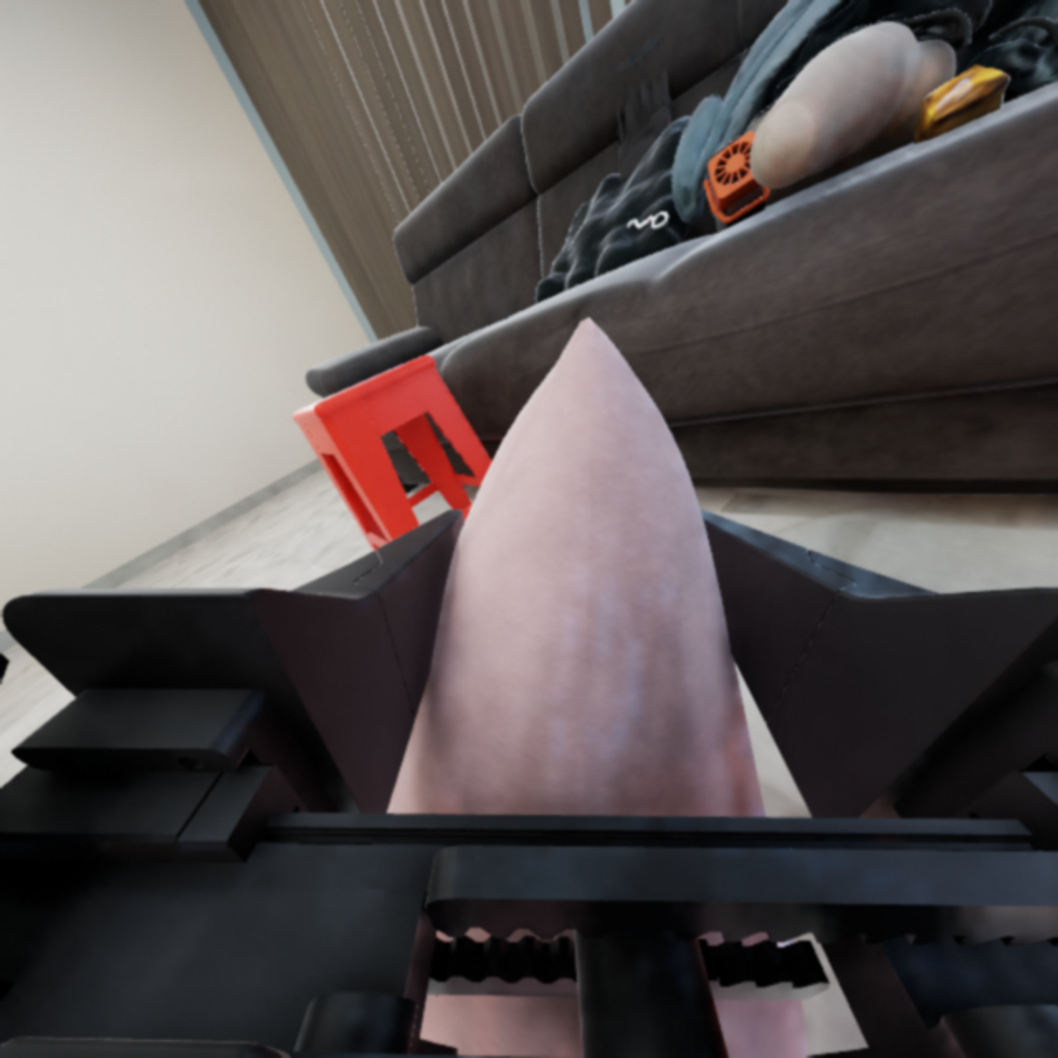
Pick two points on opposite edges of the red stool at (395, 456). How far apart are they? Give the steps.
Physical size ≈ 34.0 cm
Opposite edges: (337, 490), (465, 417)
Size in the image = √((465 − 337)² + (490 − 417)²) = 147 px
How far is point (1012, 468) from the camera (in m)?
0.43
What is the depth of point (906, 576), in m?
0.47
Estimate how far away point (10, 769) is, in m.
0.88
